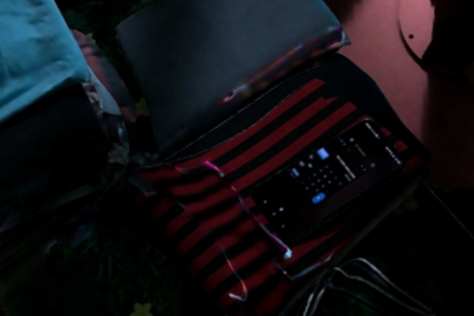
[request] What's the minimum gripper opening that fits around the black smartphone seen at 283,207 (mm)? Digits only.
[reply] 78
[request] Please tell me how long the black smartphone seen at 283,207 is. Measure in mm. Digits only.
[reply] 167
